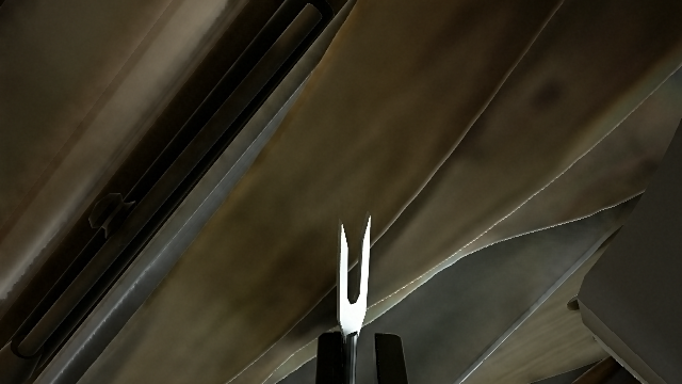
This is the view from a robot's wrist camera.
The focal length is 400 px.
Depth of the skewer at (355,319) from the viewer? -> About 0.081 m
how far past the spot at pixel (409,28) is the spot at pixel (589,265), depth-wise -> About 0.050 m
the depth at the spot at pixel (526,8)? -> About 0.071 m
